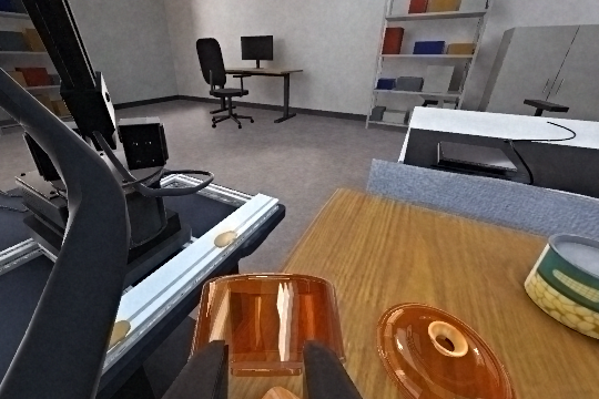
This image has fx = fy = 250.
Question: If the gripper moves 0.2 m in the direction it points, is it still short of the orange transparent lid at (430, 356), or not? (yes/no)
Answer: no

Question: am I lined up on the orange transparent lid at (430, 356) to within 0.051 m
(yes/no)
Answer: no

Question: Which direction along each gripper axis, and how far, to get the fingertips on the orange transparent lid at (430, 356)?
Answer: right by 0.111 m, then down by 0.048 m, then forward by 0.074 m

